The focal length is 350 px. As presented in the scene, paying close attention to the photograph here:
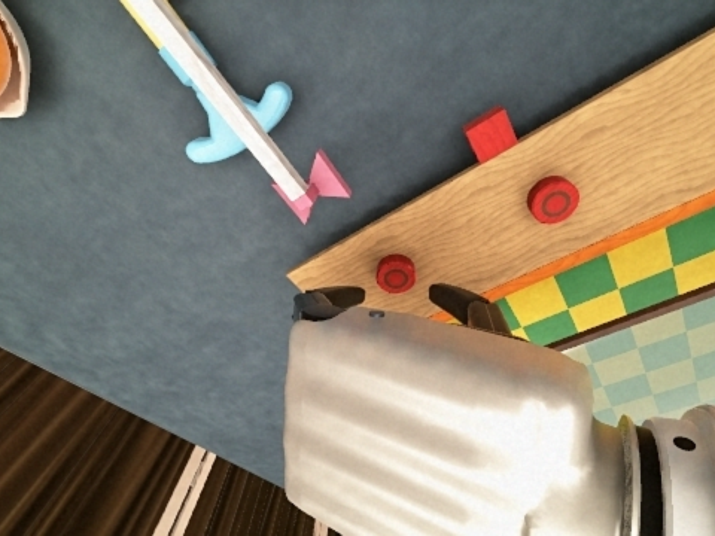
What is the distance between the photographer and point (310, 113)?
221 millimetres

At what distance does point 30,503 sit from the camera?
609 millimetres

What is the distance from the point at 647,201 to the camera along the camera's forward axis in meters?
0.189

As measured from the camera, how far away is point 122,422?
2.436 ft

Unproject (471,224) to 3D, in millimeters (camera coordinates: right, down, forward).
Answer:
(71, -27, 208)

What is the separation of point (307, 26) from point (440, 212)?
12.7 centimetres

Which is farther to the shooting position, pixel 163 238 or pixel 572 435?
pixel 163 238

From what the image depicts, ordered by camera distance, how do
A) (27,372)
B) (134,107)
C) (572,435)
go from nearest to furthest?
(572,435)
(134,107)
(27,372)

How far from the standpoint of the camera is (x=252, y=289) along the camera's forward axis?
1.006ft

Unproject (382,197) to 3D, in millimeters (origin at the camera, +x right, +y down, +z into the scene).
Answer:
(19, -51, 248)

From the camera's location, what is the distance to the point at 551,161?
0.182 m

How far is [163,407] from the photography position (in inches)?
16.40

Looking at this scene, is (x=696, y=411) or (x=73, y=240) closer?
(x=696, y=411)

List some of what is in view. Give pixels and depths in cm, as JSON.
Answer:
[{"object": "long thin stick", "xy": [160, 18], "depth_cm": 13.2}, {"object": "draughtsman", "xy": [392, 267], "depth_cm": 21.8}]

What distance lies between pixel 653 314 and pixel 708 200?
0.303 feet

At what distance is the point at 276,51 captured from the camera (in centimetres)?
20.4

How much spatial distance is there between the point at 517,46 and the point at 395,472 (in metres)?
0.221

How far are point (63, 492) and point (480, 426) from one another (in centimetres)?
82.1
